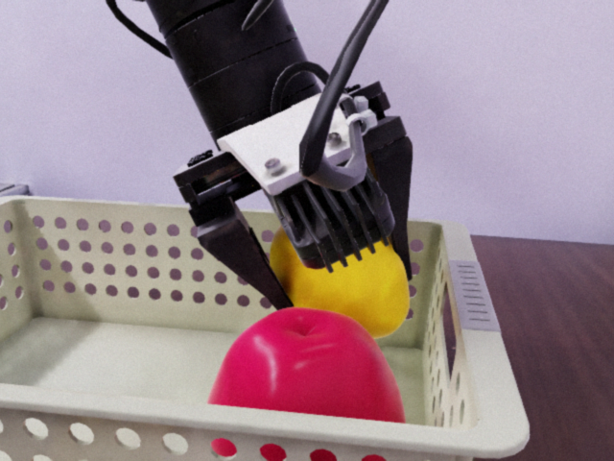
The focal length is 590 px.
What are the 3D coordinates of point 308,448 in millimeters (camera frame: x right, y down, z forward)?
(0, 64, 174)

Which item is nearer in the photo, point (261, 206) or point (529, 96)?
point (529, 96)

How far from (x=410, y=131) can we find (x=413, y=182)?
0.191ft

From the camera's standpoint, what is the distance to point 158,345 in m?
0.371

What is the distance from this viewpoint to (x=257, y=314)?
1.246 ft

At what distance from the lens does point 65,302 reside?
1.311 feet

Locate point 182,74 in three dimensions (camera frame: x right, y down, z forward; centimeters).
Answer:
(-5.7, -7.1, 27.3)

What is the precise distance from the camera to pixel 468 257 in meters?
0.292

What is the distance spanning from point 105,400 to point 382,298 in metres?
0.142

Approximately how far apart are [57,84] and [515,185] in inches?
21.27

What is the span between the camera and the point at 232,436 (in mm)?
176

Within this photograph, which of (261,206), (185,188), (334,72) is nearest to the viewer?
(334,72)

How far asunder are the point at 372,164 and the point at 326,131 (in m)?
0.142

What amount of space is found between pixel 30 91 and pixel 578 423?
2.229ft

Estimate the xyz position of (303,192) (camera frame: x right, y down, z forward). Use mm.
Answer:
(-1, -13, 204)

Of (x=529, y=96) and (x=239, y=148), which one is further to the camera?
(x=529, y=96)

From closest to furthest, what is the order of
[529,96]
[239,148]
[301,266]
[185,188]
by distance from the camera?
[239,148] → [185,188] → [301,266] → [529,96]

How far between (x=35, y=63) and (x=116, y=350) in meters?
0.476

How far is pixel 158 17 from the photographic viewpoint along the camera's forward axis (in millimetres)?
264

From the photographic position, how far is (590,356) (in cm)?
36.5

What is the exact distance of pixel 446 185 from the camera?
2.146 feet

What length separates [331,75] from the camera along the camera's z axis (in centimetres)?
13.1

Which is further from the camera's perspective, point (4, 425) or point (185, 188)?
point (185, 188)
